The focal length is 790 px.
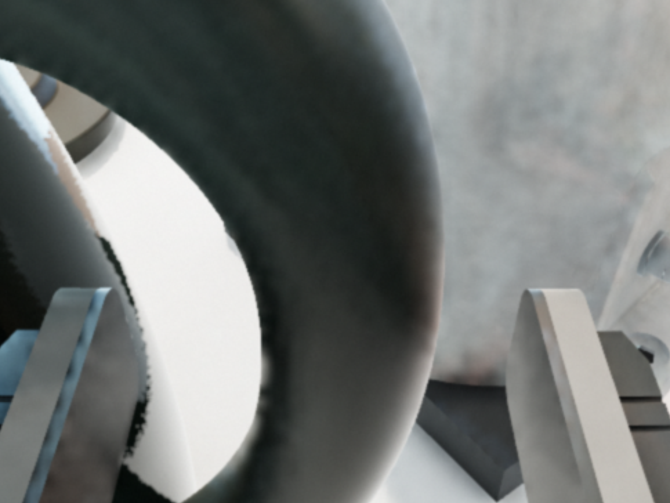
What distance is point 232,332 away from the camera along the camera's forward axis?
0.305 meters

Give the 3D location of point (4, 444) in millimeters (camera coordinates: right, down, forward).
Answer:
(-35, 20, 83)

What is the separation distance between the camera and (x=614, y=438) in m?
0.083

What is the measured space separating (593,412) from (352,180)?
36mm

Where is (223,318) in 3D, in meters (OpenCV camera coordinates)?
(-0.044, 0.026, 0.310)

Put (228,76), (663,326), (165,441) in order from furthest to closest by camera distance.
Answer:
(663,326)
(165,441)
(228,76)

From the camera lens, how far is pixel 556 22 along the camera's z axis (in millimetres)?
197

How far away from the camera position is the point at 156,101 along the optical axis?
0.078 m

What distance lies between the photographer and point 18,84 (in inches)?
5.70

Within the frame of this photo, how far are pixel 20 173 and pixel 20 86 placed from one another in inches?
0.91

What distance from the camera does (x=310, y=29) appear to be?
0.251 feet

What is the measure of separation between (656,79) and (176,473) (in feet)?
0.552

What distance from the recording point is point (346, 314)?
92mm

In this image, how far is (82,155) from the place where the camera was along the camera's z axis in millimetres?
390

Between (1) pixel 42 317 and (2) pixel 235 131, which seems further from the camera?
(1) pixel 42 317

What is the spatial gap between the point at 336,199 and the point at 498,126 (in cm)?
14.3

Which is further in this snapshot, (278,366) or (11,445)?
(278,366)

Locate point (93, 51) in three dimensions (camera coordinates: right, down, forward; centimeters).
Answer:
(-2.3, -1.9, 7.6)

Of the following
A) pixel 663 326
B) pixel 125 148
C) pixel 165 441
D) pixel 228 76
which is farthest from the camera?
pixel 125 148

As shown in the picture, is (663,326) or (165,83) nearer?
(165,83)

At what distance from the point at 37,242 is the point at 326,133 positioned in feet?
0.239

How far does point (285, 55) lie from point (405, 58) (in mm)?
22

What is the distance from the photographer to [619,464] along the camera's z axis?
0.264 feet
